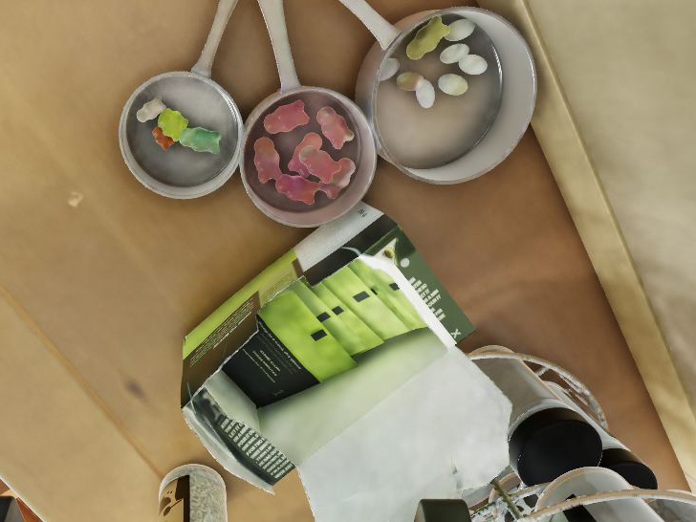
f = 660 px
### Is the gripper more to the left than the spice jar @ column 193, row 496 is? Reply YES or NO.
NO.

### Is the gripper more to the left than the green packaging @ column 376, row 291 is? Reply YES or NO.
YES.

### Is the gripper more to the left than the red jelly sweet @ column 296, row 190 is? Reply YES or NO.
YES.

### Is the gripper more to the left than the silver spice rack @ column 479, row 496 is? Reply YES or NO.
YES.

